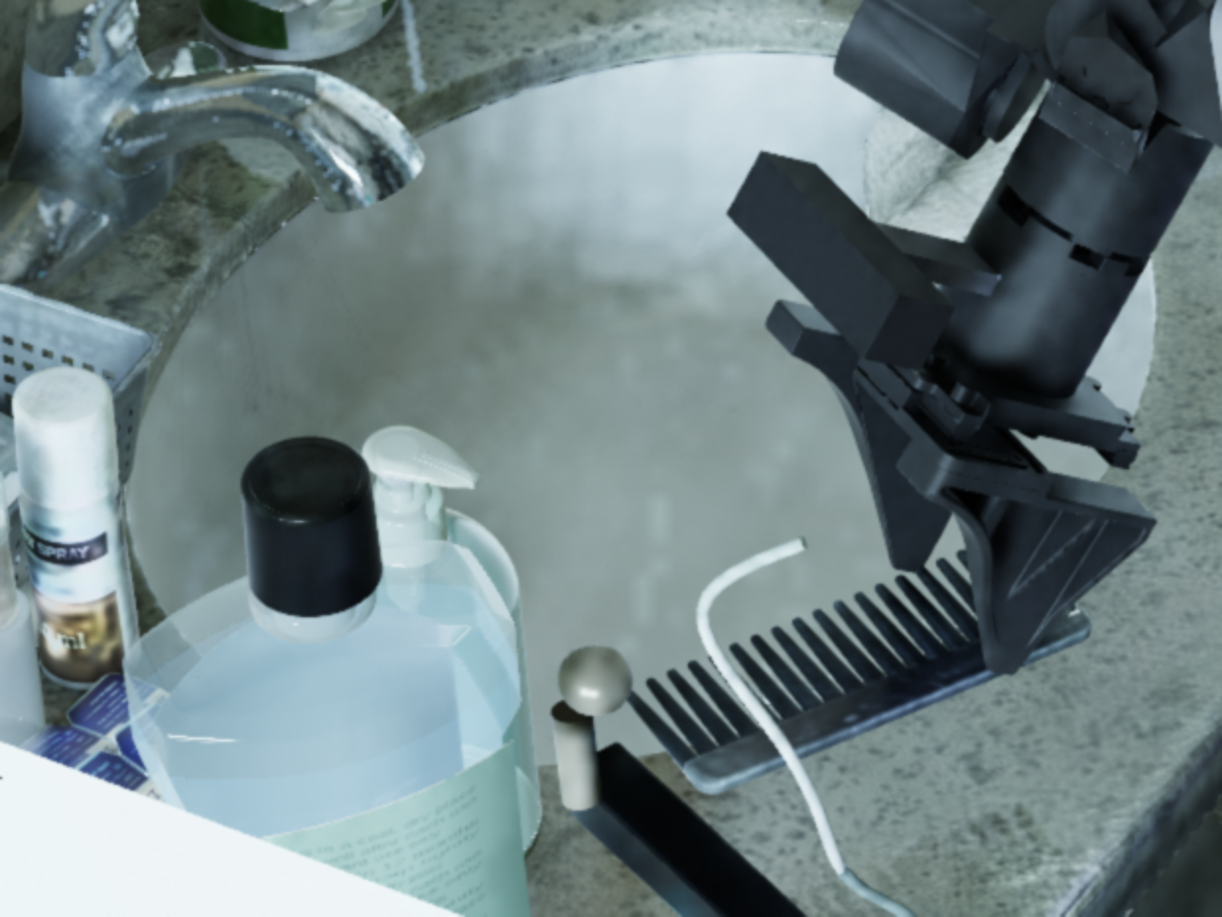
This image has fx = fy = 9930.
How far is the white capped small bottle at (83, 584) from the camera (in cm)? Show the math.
Actual size ≈ 3.5 cm
Edge pixels: (31, 591), (131, 578)
Size in the image = √((131 − 31)² + (591 − 578)²) = 101 px
Distance = focal length × actual size ÷ size in the image = 9930 × 3.5 ÷ 101 = 344.1 cm
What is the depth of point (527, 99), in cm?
372.4
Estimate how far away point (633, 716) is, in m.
3.629
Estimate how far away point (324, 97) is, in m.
3.561
